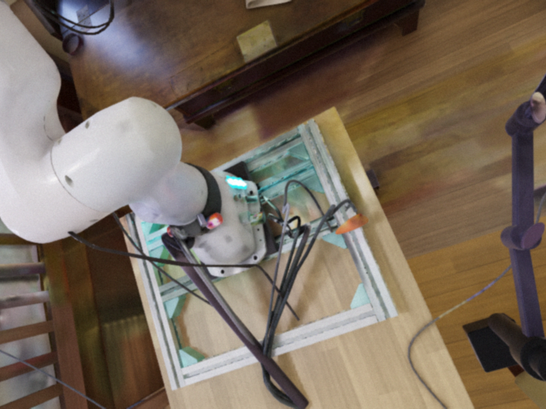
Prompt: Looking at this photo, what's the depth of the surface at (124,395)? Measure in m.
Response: 1.42 m

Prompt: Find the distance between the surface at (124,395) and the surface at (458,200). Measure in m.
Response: 1.49 m

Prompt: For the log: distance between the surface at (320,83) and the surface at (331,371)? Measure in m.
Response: 1.22 m

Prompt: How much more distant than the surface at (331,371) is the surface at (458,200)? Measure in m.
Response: 0.63 m

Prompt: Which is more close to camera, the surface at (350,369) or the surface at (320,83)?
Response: The surface at (350,369)

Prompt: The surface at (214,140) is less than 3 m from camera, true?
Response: Yes

